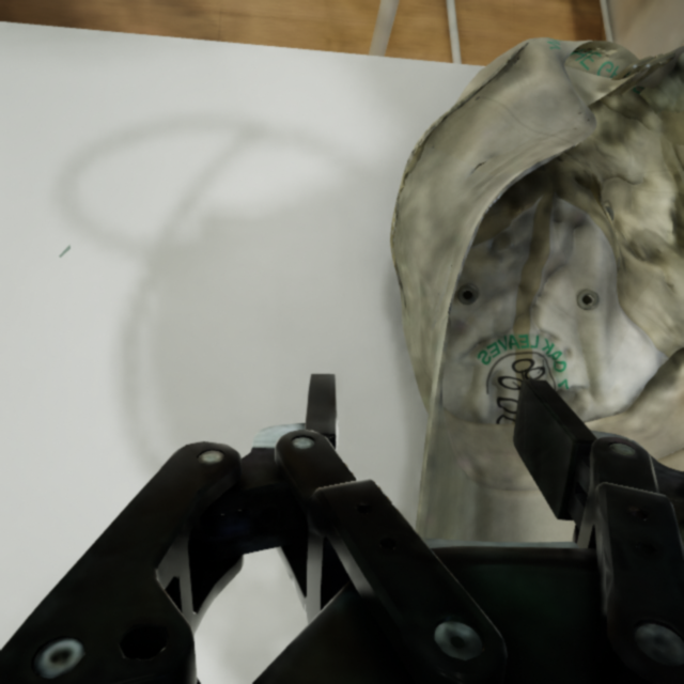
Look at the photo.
- sensor-to-pixel (476, 607) distance (cm): 7.5
- pixel (679, 2) camera range (cm): 78.0
- pixel (664, 617) camera range (cm): 7.5
- measured distance pixel (679, 2) to pixel (664, 617) (cm): 95.6
- camera-nearest of pixel (285, 618) and pixel (21, 20): pixel (285, 618)
- dist pixel (285, 618) to pixel (21, 20) (cm): 122.7
